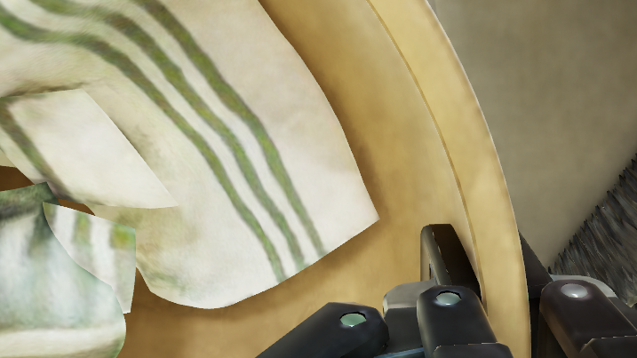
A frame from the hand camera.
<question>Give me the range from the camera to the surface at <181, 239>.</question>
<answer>28 cm</answer>
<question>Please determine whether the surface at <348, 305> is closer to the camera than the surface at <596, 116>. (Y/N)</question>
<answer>Y</answer>
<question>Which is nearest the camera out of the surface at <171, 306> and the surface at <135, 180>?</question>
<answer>The surface at <135, 180></answer>
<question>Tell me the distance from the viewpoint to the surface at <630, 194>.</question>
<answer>34 cm</answer>
